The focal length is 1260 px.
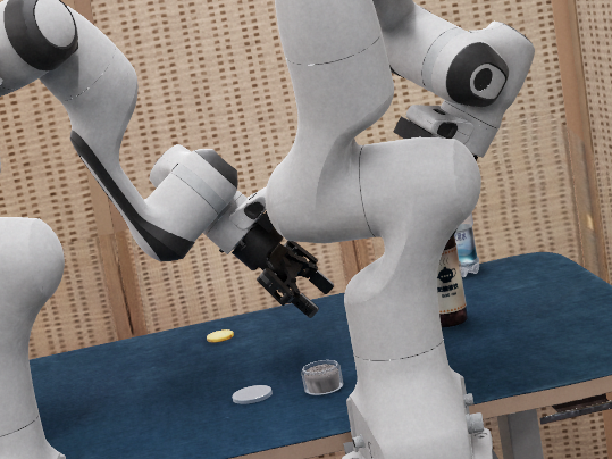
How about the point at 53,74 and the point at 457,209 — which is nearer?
the point at 457,209

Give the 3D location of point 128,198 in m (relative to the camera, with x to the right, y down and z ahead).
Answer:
(-0.255, -0.045, 1.805)

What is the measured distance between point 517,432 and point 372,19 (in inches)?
36.78

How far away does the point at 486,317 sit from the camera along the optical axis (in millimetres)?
2064

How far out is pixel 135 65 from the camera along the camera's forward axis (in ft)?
8.485

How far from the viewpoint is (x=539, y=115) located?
2588 millimetres

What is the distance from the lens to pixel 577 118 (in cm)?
257.9

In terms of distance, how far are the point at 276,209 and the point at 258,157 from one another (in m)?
1.163

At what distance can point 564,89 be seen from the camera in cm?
256.8

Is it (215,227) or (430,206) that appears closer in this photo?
(430,206)

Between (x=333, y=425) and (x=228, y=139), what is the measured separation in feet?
3.408

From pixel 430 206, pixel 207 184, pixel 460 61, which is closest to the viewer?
pixel 430 206

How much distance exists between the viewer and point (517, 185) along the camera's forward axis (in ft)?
8.606

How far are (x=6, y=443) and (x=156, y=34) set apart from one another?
1.291 meters

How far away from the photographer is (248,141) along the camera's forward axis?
2.622m

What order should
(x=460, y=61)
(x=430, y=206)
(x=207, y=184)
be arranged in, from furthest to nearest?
(x=207, y=184) > (x=460, y=61) > (x=430, y=206)

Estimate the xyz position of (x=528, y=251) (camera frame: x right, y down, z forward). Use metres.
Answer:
(0.467, 0.047, 2.652)

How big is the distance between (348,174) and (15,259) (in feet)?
1.277

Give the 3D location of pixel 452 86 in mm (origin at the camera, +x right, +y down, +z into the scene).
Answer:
(195, -190, 1682)

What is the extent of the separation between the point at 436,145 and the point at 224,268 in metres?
1.290

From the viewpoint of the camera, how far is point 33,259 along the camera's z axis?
141.2cm

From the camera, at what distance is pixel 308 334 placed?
215.1cm
